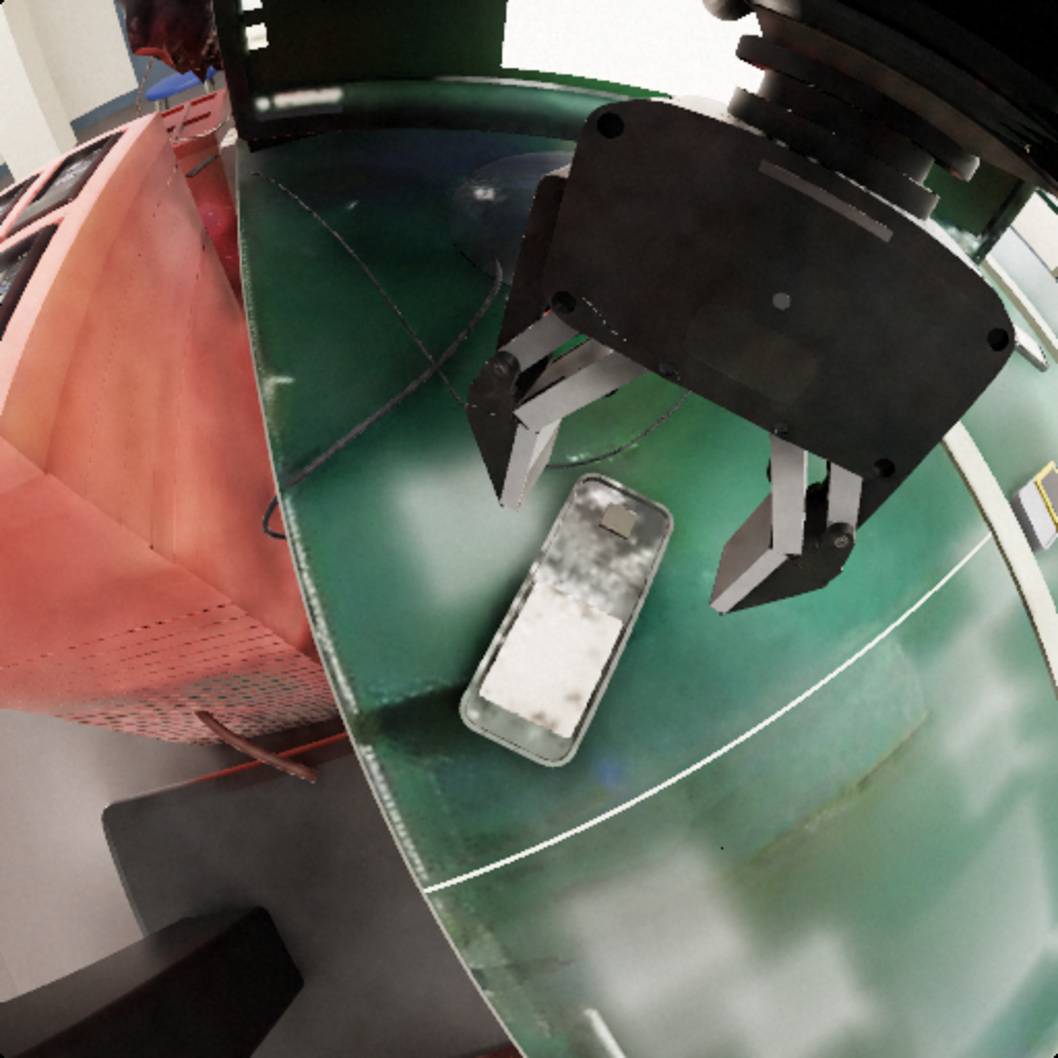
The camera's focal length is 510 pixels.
Prompt: the handset near (x=598, y=608) broader than 7 cm
Response: No.

Prompt: how far away is the handset near (x=598, y=608) from the camera in this shot
(in centimeters)
Response: 20 cm.

